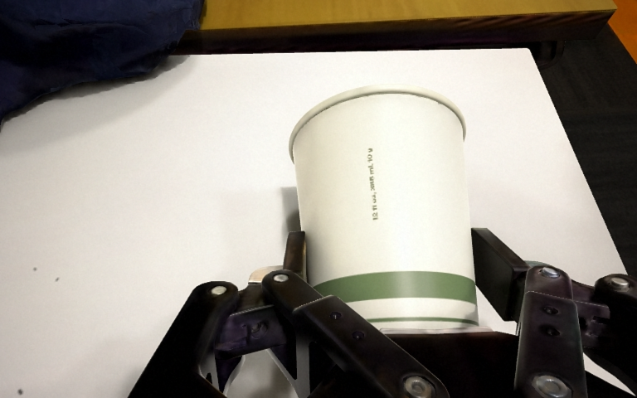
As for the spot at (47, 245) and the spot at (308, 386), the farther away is the spot at (47, 245).
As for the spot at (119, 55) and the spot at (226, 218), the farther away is the spot at (119, 55).
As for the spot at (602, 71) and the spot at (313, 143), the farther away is the spot at (602, 71).
